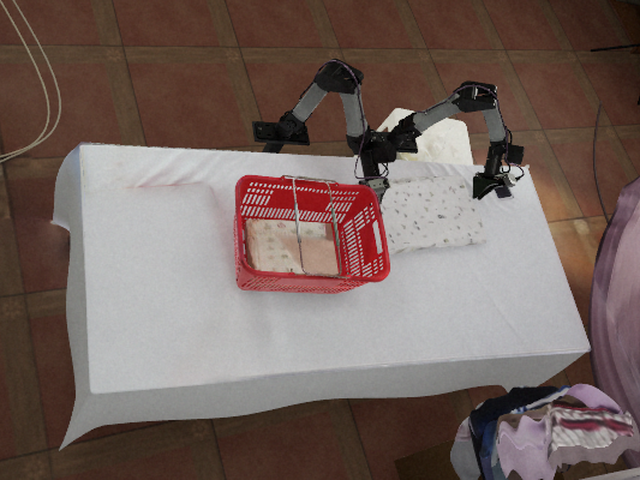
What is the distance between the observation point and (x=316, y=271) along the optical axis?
7.343 feet

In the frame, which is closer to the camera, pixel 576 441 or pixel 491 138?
pixel 576 441

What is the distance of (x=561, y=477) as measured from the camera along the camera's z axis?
2.589 metres

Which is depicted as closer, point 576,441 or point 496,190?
point 576,441

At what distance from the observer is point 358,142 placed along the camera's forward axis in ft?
7.615

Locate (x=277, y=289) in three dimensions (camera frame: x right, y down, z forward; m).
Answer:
(-0.134, 0.159, 2.219)

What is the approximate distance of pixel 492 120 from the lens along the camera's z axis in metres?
2.474

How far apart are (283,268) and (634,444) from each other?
1197 millimetres

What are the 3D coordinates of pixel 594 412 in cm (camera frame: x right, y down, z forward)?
(85.4, 53.5, 217.9)

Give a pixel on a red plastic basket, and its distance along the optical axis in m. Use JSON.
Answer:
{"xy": [322, 202], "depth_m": 2.283}

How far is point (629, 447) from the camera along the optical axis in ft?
7.013

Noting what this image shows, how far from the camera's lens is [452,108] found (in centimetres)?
246.1

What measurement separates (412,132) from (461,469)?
48.00 inches

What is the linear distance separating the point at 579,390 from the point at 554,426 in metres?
0.181

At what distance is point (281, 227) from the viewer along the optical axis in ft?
7.512

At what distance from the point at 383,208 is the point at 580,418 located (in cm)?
95.4

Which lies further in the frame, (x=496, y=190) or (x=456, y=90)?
(x=496, y=190)

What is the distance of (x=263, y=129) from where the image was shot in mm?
2487
